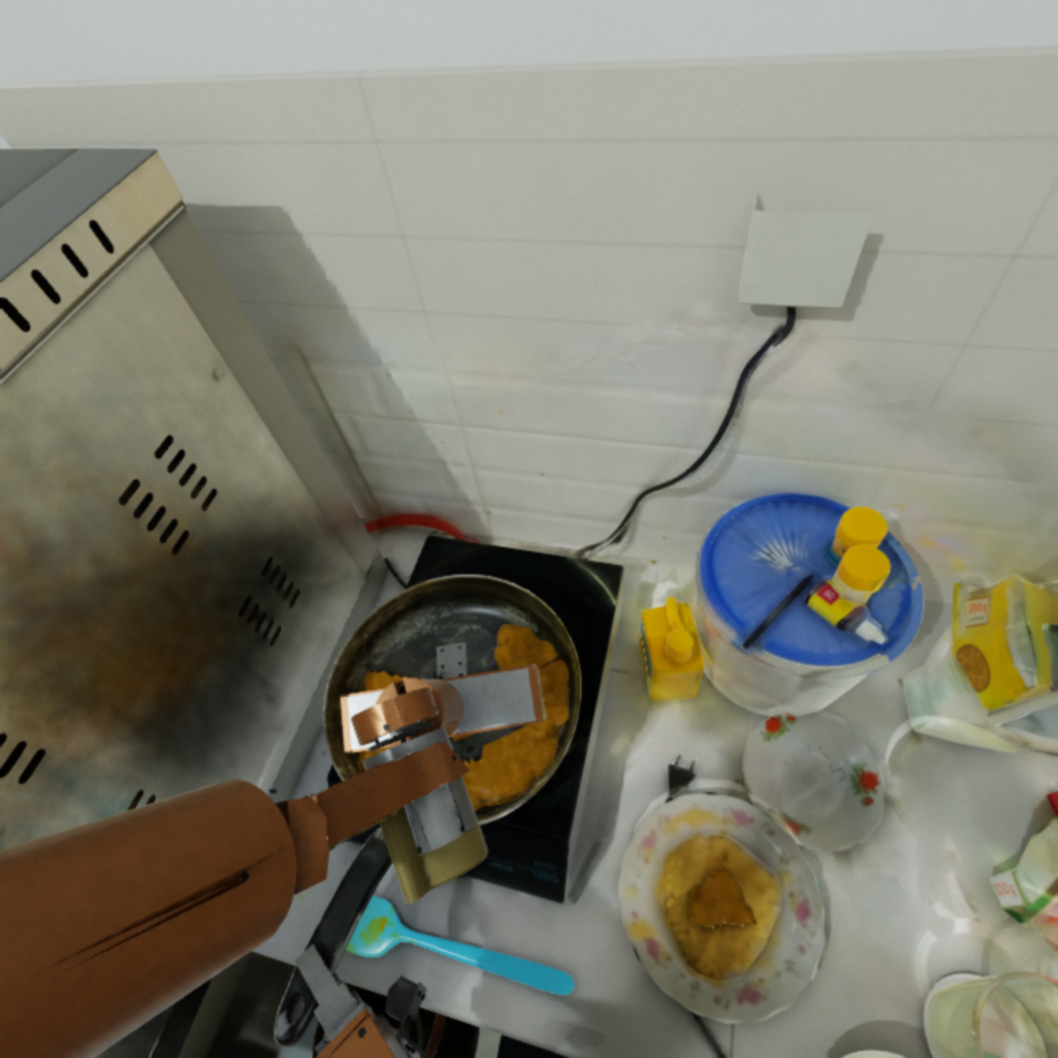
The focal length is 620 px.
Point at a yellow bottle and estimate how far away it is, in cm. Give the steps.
Location: (666, 685)
Edges: (657, 586), (680, 698)
Apparent size = sqrt((680 - 657)^2 + (698 - 586)^2) = 114 px
True size: about 14.5 cm
Depth = focal length * true size / apparent size = 620 * 14.5 / 114 = 78.9 cm
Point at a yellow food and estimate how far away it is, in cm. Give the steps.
Location: (755, 879)
Edges: (680, 949), (752, 855)
Apparent size = sqrt((752 - 680)^2 + (949 - 855)^2) = 118 px
True size: about 12.2 cm
Depth = focal length * true size / apparent size = 620 * 12.2 / 118 = 64.1 cm
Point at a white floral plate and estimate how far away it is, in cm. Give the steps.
Location: (801, 933)
Edges: (633, 951), (809, 863)
Apparent size = sqrt((809 - 633)^2 + (951 - 863)^2) = 197 px
True size: about 20.4 cm
Depth = focal length * true size / apparent size = 620 * 20.4 / 197 = 64.2 cm
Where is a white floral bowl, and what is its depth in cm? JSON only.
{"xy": [780, 773], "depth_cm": 73.0}
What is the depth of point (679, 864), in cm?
67.8
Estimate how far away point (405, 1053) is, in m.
0.448
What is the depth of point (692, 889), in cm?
66.2
